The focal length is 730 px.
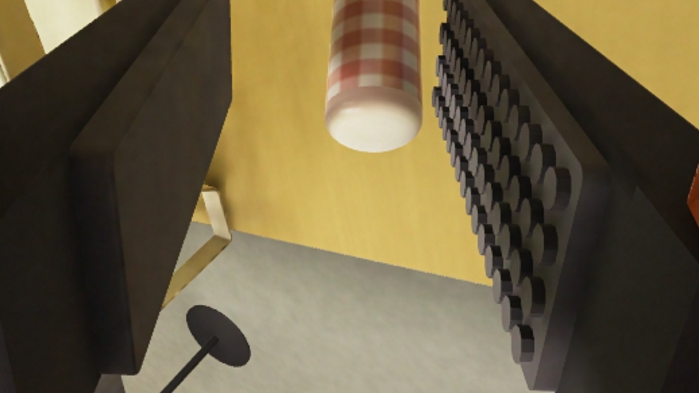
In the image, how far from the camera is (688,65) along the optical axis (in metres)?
0.233

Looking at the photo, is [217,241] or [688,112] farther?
[217,241]

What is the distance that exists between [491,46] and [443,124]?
0.076 ft

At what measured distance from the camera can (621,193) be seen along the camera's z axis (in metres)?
0.048

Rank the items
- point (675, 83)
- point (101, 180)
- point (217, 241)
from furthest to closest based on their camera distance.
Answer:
point (217, 241), point (675, 83), point (101, 180)

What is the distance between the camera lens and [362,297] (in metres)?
1.594

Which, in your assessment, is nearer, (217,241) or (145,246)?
(145,246)

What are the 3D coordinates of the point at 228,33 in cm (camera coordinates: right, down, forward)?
(-1.7, -2.4, 10.5)

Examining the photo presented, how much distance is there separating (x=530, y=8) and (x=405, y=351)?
1584 mm

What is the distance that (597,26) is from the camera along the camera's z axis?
241 mm

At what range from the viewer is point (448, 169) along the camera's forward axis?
0.305 metres

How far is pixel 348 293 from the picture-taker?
1.611 metres

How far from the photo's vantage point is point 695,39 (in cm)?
22.8

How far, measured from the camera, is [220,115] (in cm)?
10.0

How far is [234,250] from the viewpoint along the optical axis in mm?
1747

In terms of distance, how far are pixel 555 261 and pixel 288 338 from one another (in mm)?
1829

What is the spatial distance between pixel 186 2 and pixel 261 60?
24.5cm

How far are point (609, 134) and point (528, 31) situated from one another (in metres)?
0.026

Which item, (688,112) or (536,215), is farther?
(688,112)

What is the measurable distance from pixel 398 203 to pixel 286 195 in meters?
0.065

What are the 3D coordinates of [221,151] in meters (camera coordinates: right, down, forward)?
(-0.066, -0.023, 0.374)

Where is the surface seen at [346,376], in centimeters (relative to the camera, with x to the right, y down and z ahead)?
(-0.9, 44.5, 180.0)

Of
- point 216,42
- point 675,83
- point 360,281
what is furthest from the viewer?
point 360,281
